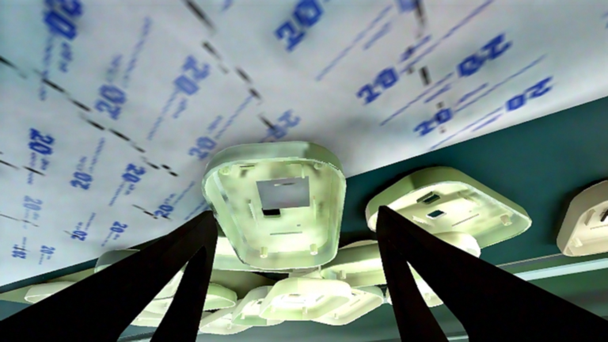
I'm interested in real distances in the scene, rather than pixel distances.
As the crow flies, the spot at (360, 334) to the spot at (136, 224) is 22.5 inches.
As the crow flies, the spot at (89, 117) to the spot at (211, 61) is 1.9 inches.
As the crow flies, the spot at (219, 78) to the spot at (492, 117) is 3.7 inches.
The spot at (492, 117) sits 3.8 inches from the camera.
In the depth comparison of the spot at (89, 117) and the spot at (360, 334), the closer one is the spot at (89, 117).
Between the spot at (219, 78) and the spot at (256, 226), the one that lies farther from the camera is the spot at (256, 226).
